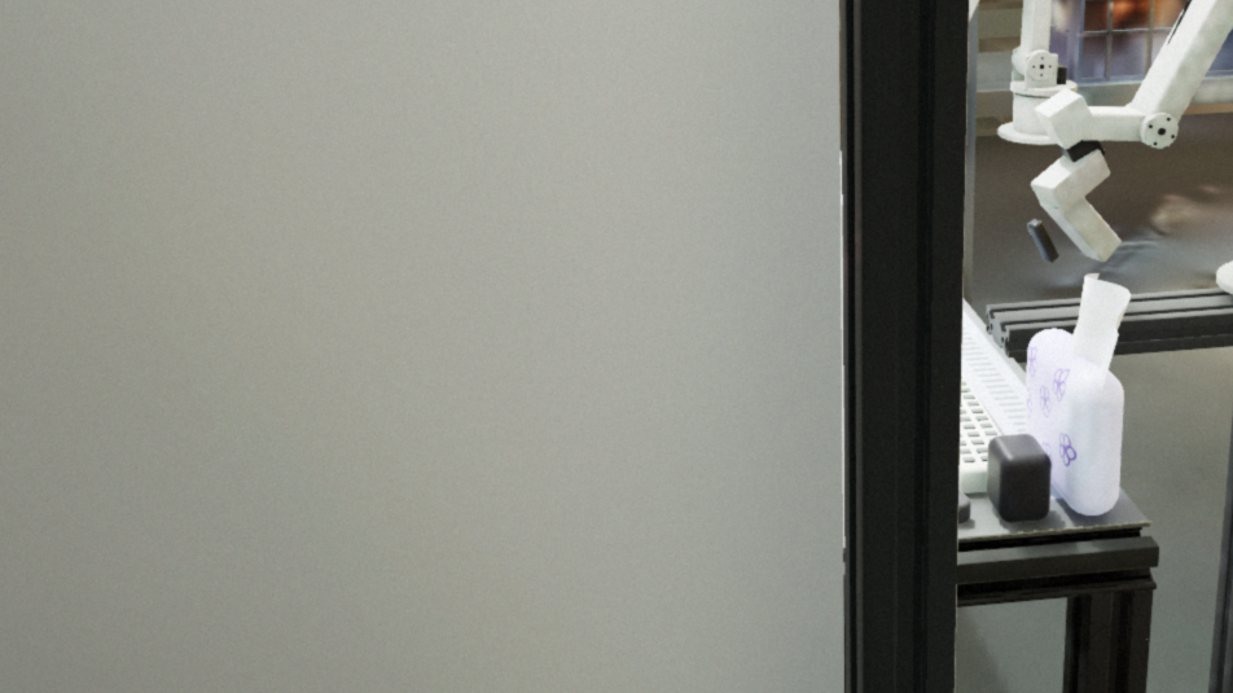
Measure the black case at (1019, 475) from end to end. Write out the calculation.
Real size ≈ 5.5 cm
Edge pixels: (1019, 433), (1019, 523)
Size in pixels = 523 - 433 = 90 px
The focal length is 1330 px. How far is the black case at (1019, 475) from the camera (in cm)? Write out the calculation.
Depth = focal length * real size / size in pixels = 1330 * 5.5 / 90 = 81.3 cm
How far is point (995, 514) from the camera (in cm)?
82.7
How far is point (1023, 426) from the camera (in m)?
0.945
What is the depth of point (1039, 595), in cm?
79.5
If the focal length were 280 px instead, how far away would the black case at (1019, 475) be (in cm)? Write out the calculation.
Depth = focal length * real size / size in pixels = 280 * 5.5 / 90 = 17.1 cm
